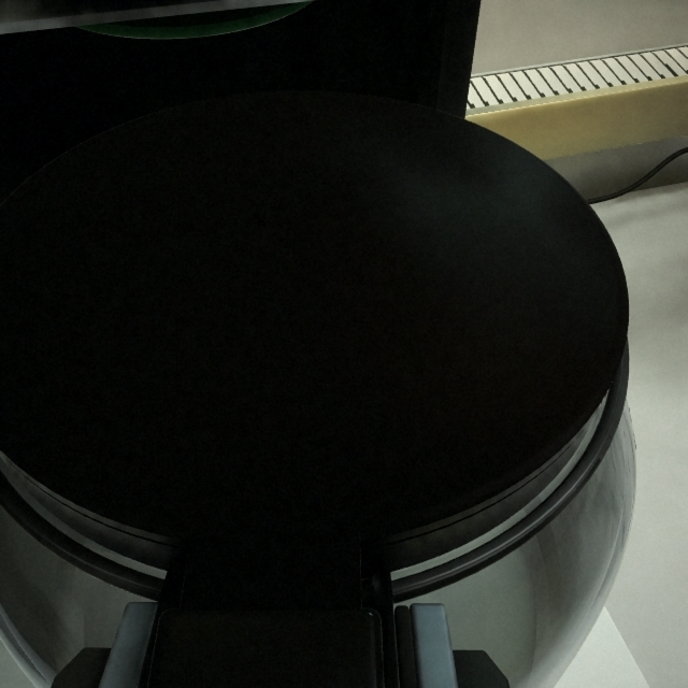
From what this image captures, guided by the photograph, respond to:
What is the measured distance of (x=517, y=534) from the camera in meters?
0.101

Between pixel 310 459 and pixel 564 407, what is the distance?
3.8 cm

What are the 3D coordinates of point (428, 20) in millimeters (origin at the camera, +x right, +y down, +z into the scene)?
(31, -119, 259)

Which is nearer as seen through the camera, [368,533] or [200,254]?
[368,533]

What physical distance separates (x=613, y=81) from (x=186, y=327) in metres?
0.593

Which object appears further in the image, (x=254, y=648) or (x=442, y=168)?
(x=442, y=168)

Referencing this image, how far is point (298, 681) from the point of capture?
2.96 inches

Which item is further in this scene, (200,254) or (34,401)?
(200,254)

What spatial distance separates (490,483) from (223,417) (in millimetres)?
38

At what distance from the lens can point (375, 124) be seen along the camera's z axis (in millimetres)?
153

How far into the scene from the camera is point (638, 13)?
617 mm

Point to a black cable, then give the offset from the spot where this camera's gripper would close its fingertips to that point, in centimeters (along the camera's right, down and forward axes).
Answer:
[625,191], offset (24.8, -17.3, 49.7)

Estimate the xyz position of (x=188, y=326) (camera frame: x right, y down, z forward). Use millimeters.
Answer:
(-24, -3, 110)

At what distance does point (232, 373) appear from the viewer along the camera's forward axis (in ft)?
0.339

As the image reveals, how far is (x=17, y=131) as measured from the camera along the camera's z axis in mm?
292

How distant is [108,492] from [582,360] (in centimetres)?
7.1

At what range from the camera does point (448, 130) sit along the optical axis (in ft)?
0.499

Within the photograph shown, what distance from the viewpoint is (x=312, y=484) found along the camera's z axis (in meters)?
0.092
